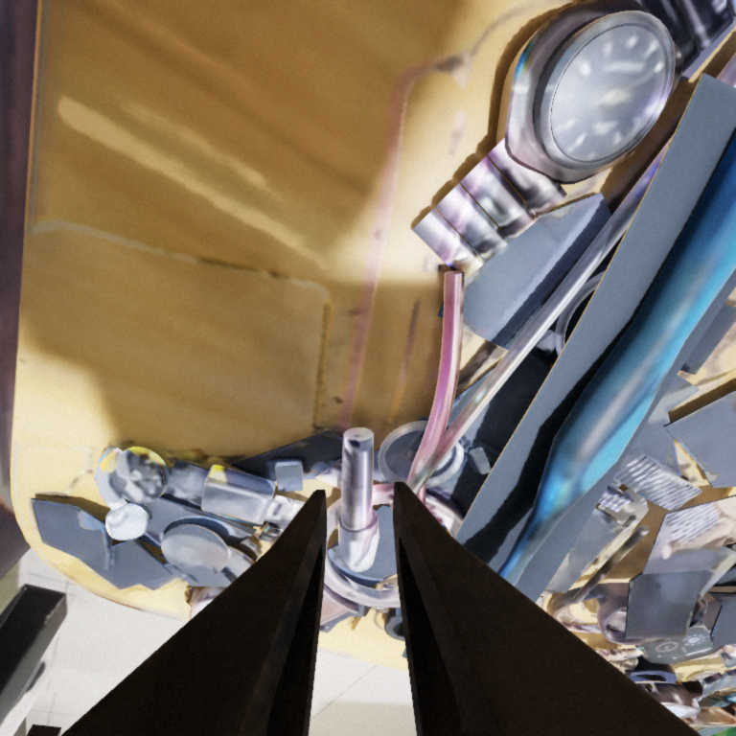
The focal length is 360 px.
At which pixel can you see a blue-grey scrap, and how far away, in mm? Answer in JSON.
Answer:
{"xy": [62, 529], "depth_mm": 141}

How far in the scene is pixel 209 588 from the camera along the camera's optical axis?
0.543 ft

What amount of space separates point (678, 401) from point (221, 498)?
0.159 m

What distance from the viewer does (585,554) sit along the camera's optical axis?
0.157 metres

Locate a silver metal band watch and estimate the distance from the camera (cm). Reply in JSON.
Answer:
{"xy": [623, 71], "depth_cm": 6.8}

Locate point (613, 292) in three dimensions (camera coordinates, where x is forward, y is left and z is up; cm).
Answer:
(8.8, -6.0, 1.8)

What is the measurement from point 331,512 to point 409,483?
3.7 centimetres

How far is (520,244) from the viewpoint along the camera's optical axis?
94 millimetres

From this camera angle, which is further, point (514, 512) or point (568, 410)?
point (514, 512)

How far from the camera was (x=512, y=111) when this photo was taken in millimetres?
74

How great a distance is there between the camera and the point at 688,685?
0.685ft

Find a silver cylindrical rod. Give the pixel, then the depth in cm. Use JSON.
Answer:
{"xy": [359, 551], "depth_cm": 12.7}

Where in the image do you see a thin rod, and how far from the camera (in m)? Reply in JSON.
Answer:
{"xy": [547, 311], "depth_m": 0.094}

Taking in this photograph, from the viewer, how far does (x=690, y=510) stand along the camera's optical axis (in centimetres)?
14.1

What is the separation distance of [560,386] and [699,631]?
0.204 meters

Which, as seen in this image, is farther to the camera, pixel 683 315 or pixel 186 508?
pixel 186 508

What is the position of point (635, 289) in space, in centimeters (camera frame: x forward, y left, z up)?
(8.9, -6.6, 1.9)

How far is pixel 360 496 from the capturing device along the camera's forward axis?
4.79 inches

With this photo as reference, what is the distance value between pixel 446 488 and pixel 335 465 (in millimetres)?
43

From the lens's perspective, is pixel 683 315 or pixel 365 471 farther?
pixel 365 471

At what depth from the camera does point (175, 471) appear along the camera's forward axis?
13.0cm
